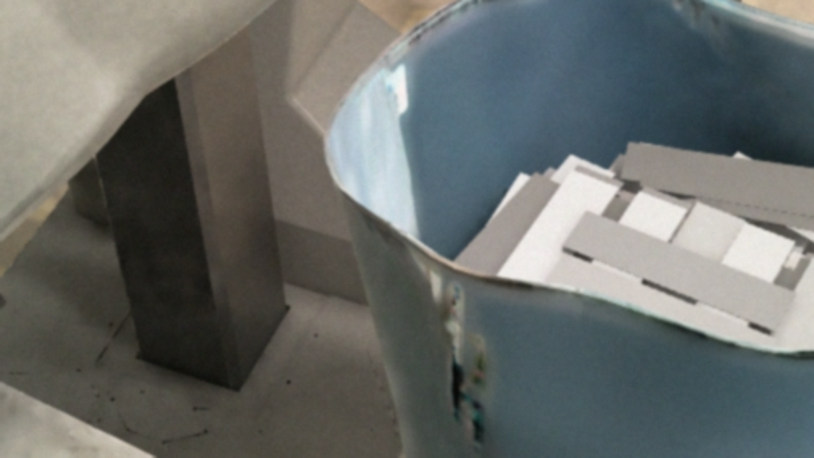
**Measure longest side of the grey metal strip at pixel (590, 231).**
0.5 ft

